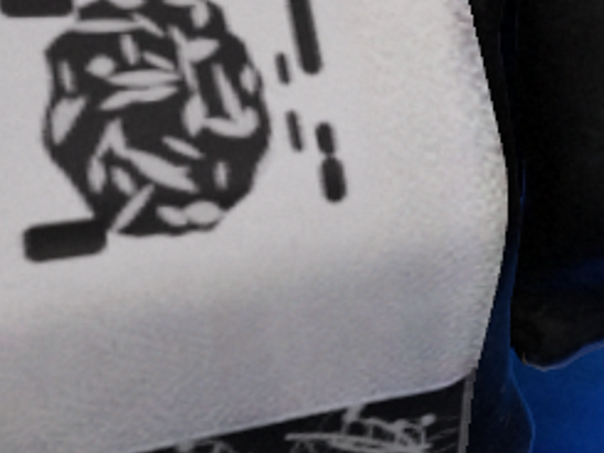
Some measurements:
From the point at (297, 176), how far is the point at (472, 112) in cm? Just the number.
1.7
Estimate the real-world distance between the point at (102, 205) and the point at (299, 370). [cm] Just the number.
2.5
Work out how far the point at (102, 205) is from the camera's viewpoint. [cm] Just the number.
9.6
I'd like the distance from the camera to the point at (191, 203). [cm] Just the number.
9.9
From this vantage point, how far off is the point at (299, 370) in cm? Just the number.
10.9
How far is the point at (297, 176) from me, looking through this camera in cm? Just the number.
10.2
